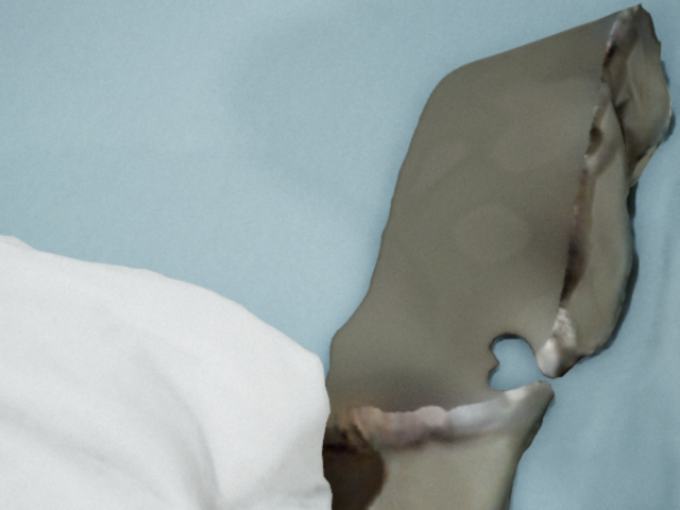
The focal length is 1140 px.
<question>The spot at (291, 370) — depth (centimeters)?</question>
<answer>39.8</answer>
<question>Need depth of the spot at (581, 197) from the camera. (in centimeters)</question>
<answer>51.5</answer>
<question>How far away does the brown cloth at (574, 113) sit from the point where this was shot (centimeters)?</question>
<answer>52.6</answer>
